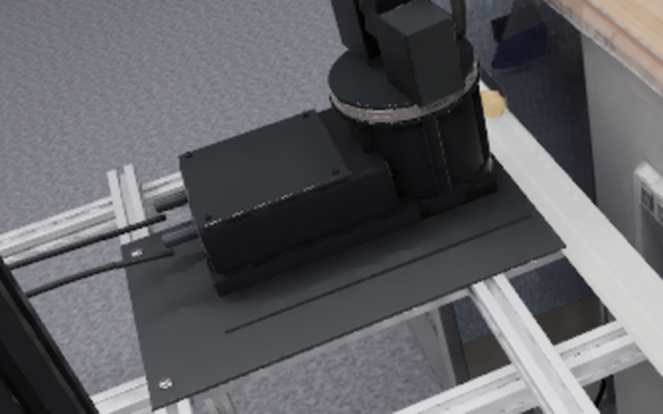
[request] From the camera, how far is point (407, 24)? (Unit: cm) Number only.
[reply] 53.7
[request] What distance is point (73, 170) from the camera at? (Unit: cm) Number only.
[reply] 197.0
[request] Which is further off, point (245, 411) or point (237, 142)?
[reply] point (245, 411)
[request] For this image, is point (271, 338) less than 40 cm away from the camera? Reply YES or NO.
[reply] NO
[request] Say the depth of point (304, 294). (Unit: cm) Number only.
[reply] 58.6
